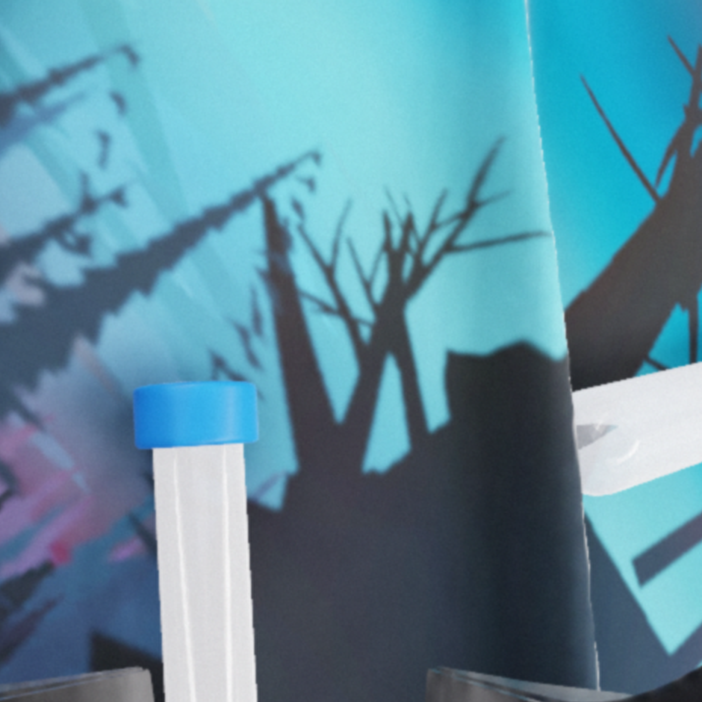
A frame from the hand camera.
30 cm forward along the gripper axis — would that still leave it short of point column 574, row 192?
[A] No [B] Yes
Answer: [A]
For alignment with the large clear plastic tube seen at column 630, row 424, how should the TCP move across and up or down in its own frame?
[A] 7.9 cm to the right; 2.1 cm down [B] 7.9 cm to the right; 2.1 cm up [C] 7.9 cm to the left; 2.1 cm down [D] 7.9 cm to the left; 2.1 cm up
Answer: [B]
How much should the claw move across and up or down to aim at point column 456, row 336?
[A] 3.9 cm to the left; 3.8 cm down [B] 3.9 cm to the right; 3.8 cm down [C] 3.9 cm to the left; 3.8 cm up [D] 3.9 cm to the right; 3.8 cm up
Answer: [D]
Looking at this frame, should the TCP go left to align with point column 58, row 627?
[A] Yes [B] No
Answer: [A]
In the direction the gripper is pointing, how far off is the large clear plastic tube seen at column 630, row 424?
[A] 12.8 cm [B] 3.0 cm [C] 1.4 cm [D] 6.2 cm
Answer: [D]
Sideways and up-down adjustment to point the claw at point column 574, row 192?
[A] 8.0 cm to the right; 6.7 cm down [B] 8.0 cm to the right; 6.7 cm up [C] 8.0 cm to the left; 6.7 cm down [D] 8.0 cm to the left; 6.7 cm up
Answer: [B]
